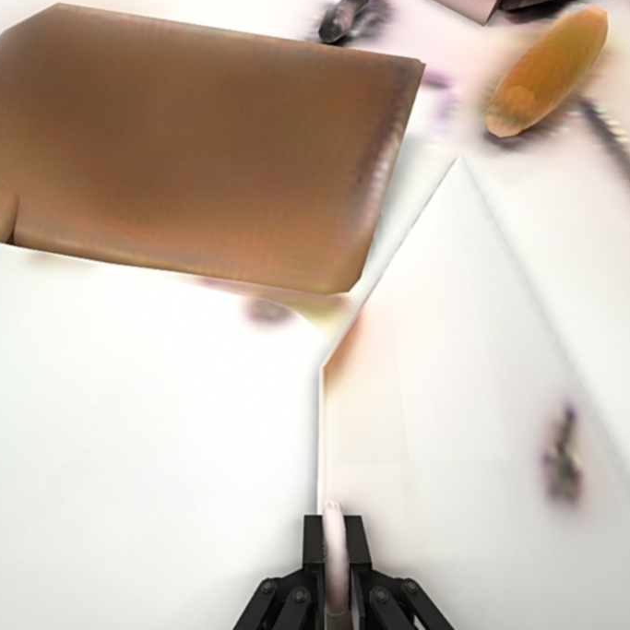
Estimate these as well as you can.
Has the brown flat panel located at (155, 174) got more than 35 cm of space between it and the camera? no
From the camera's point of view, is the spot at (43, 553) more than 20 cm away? no
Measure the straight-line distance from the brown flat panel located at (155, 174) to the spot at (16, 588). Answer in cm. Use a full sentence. Going straight from the brown flat panel located at (155, 174) to the spot at (16, 588) covers 21.3 cm.
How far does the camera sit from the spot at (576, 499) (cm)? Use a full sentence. Measured from the camera, the spot at (576, 499) is 11.6 cm away.
